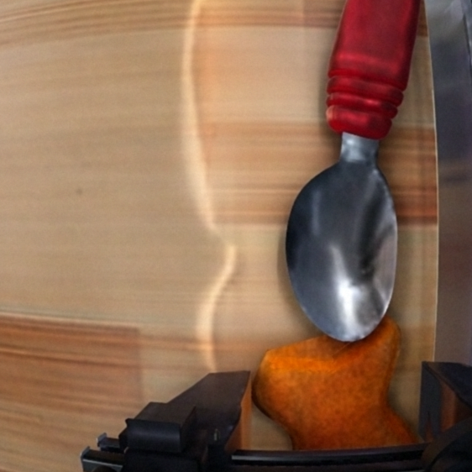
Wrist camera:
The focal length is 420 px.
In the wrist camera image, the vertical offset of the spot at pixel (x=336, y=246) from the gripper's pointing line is 4 cm up.
